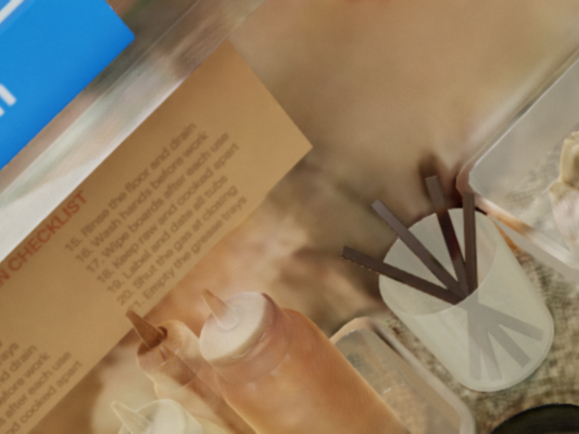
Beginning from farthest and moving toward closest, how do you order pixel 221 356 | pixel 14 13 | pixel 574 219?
1. pixel 574 219
2. pixel 221 356
3. pixel 14 13

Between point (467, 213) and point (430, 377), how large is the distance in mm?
109

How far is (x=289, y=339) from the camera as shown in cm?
93.6

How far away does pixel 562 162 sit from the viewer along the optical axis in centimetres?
113.6

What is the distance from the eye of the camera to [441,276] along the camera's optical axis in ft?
3.57

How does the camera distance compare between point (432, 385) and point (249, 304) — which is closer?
point (249, 304)

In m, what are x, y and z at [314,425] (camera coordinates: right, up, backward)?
(0.014, -0.121, -0.955)

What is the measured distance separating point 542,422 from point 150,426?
0.814 feet

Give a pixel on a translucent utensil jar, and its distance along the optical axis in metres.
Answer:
[499,332], 1.057 metres

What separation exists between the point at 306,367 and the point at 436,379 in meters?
0.14

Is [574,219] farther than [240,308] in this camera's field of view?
Yes

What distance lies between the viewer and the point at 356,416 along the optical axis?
3.191 feet

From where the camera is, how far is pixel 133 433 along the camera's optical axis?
3.068ft

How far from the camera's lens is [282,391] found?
0.93 meters

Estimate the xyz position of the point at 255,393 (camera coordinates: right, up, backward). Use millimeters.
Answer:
(-19, -100, -936)

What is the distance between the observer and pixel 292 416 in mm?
946

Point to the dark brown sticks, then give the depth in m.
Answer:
(463, 276), 1.087 m

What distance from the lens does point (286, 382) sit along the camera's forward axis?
0.93 meters

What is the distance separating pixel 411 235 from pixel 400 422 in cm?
13.2
